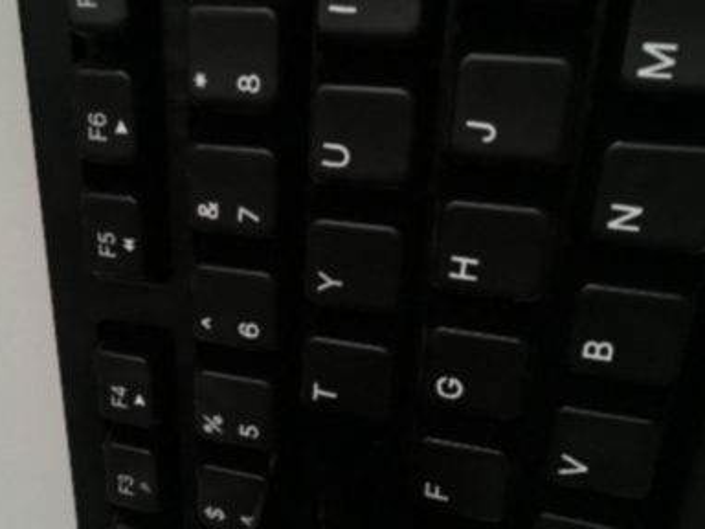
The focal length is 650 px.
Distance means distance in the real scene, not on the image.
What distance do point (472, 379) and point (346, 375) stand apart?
0.02 m

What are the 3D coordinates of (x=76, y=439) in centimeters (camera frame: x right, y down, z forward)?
(-5.5, 3.5, 12.7)

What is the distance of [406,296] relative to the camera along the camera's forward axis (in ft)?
0.32

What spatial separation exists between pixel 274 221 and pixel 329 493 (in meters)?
0.04

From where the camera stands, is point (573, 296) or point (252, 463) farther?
point (252, 463)

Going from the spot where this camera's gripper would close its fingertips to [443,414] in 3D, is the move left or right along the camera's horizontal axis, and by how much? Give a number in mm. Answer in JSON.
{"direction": "right", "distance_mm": 20}

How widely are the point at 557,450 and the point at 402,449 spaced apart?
2.7 centimetres

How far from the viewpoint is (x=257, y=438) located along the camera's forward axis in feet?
0.36

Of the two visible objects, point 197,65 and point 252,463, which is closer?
point 197,65

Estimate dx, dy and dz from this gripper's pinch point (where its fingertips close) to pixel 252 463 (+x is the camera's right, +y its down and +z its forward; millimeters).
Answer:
(-12, 2, 5)

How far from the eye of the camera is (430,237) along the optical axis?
0.332ft

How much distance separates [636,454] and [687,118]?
0.154 ft

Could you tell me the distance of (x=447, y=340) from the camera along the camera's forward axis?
96 mm

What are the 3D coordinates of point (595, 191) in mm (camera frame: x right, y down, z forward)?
(31, -9, 86)

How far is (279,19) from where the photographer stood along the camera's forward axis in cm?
8.7

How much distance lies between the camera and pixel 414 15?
8.3cm

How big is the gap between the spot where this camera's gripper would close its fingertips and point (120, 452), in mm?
38

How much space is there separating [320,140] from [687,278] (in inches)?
2.07

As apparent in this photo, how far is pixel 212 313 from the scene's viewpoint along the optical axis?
0.10 m

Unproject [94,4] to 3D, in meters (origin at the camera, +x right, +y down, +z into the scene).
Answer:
(-0.037, -0.037, 0.091)

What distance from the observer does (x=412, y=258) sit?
97mm

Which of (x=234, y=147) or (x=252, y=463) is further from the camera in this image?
(x=252, y=463)

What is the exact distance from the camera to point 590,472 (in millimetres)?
98
